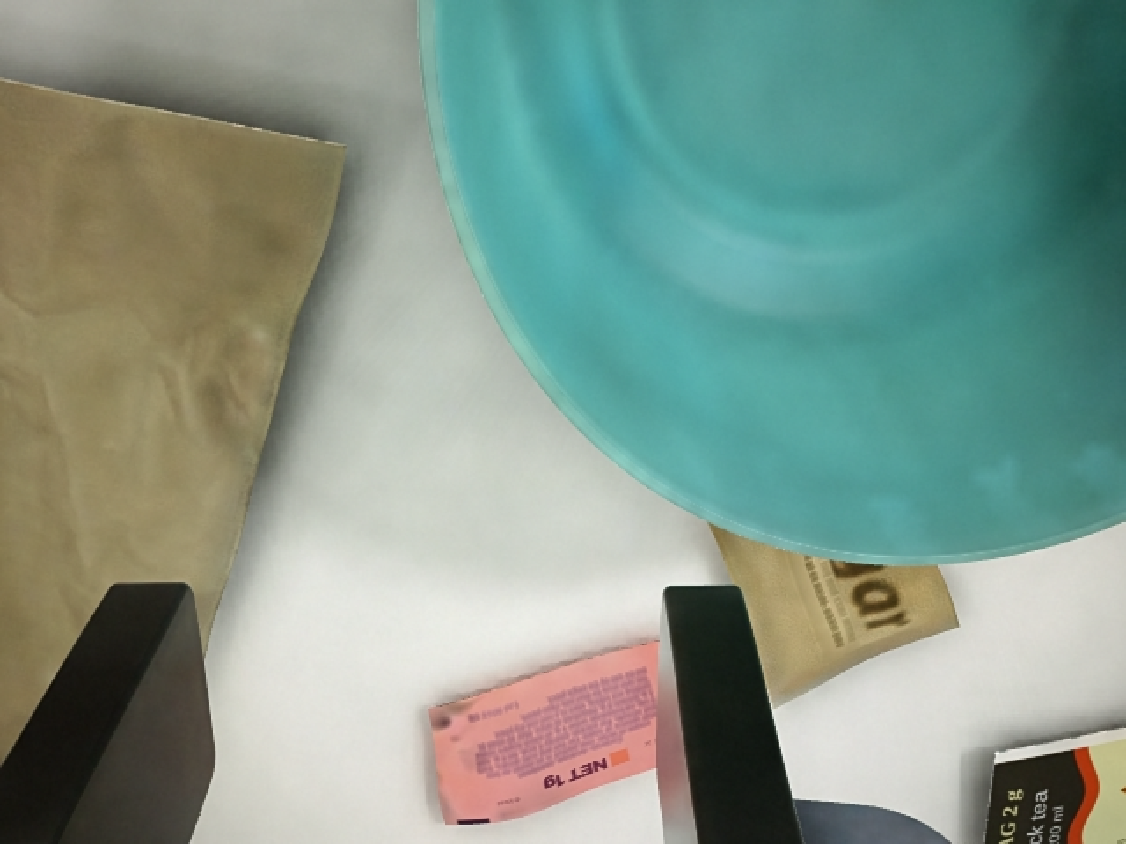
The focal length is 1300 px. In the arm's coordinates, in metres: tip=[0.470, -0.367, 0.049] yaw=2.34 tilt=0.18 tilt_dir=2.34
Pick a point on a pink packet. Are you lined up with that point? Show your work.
Pink packet: at (599, 741)
Where the gripper would land: (370, 273)
Error right in the image ≈ 0.044 m
Error up in the image ≈ -0.110 m
Image right, in the arm's axes = (cos(yaw), sin(yaw)) = (cos(2.34), sin(2.34)) = (-0.696, 0.718)
Image up, in the arm's axes = (-sin(yaw), cos(yaw)) = (-0.718, -0.696)
Move = error right × image right + error up × image up = 0.044 × (-0.696, 0.718) + (-0.110) × (-0.718, -0.696) = (0.048, 0.108) m
Target = tip + move = (0.470, -0.367) + (0.048, 0.108) = (0.518, -0.259) m
Distance to move = √(0.048² + 0.108²) = 0.118 m
Lined up (within 0.02 m)? 0.118 ≥ 0.02, so no
